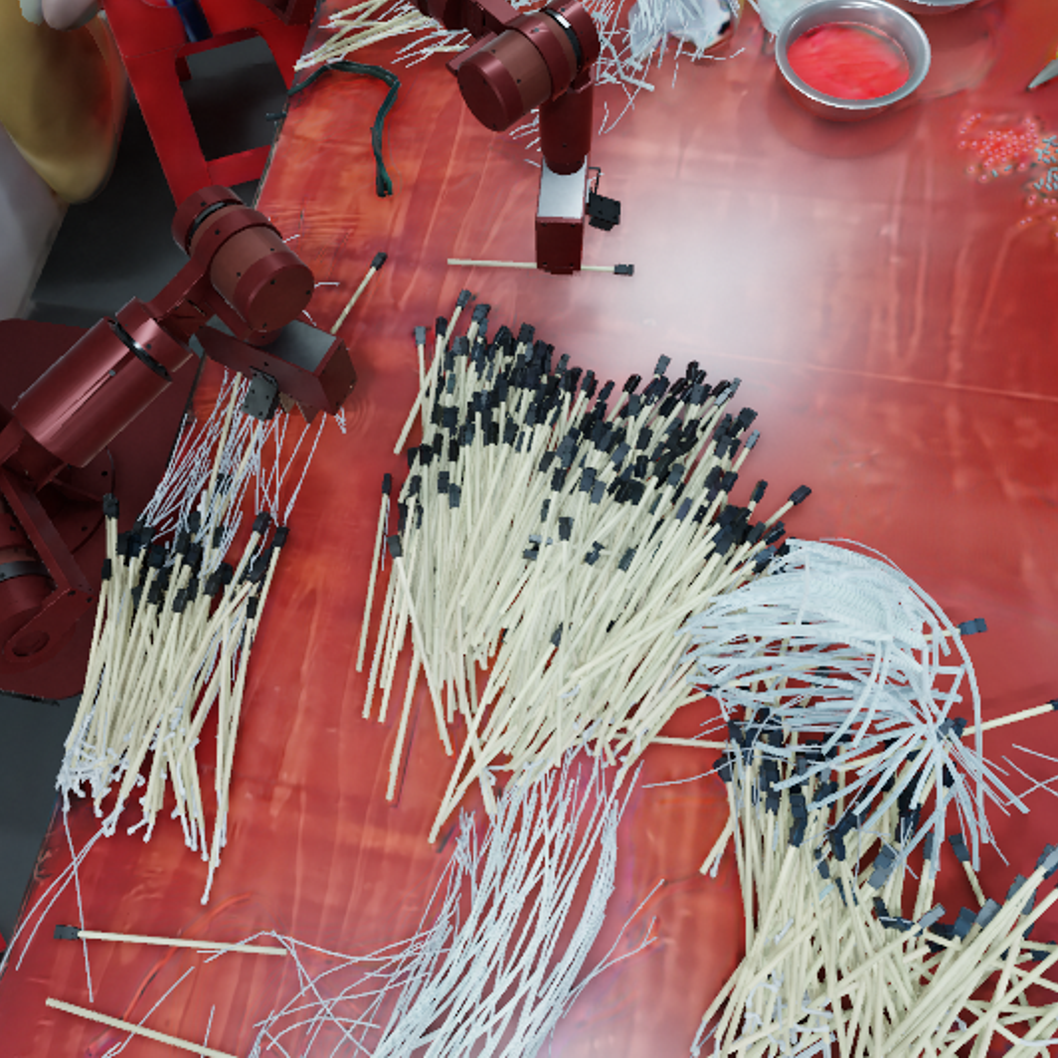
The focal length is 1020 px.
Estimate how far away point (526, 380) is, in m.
0.96
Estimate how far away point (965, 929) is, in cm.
74.6
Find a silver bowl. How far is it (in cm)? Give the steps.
Pixel: (840, 42)
Edge pixels: (785, 82), (918, 25)
Span in the image = √((918 - 785)² + (82 - 25)²) = 145 px
Actual span ≈ 16.7 cm
Distance from the camera = focal length · actual span / span in the image = 1020 · 16.7 / 145 = 117.5 cm
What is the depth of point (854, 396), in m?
1.00
